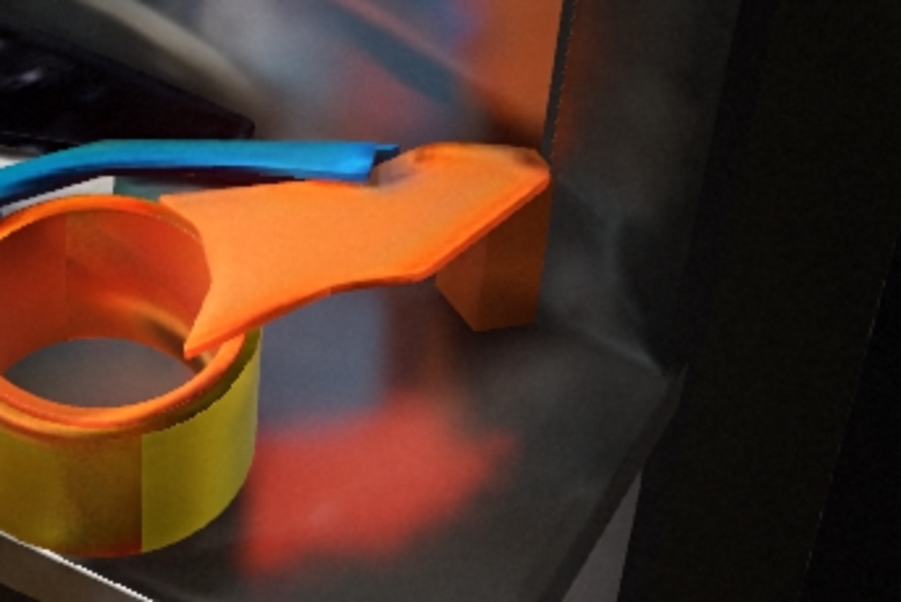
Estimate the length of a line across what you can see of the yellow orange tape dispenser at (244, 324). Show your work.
Physical size: about 9.5 cm
Edges: (244, 141), (244, 483)
Size in the image = 483 - 141 = 342 px
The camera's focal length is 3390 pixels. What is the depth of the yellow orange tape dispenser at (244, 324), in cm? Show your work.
Distance from the camera = focal length * physical size / size in the image = 3390 * 9.5 / 342 = 94.2 cm
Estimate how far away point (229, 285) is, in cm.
91.7
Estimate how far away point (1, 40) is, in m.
1.02
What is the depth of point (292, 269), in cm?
92.2
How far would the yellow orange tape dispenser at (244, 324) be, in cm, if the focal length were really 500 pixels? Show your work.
Distance from the camera = focal length * physical size / size in the image = 500 * 9.5 / 342 = 13.9 cm
